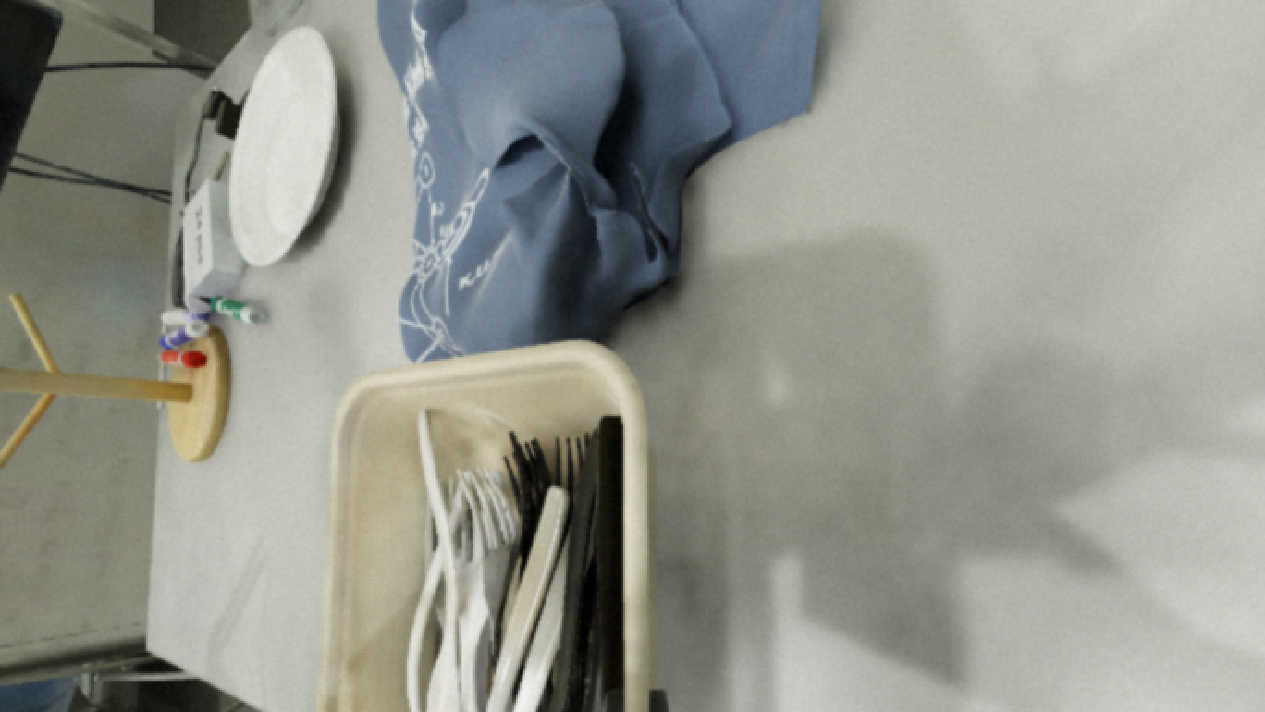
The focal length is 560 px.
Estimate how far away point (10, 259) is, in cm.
107.1
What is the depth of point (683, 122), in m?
0.286
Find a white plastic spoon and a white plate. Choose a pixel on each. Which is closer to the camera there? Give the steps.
White plastic spoon: pixel (448, 699), depth ≈ 20.9 cm
White plate: pixel (306, 130), depth ≈ 55.9 cm
Compare the depths: 20.9 < 55.9
Answer: white plastic spoon
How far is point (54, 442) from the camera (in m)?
1.095
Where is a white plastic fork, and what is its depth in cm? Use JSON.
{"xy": [496, 561], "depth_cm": 21.0}
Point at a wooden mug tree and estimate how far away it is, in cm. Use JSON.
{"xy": [204, 398], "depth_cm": 64.1}
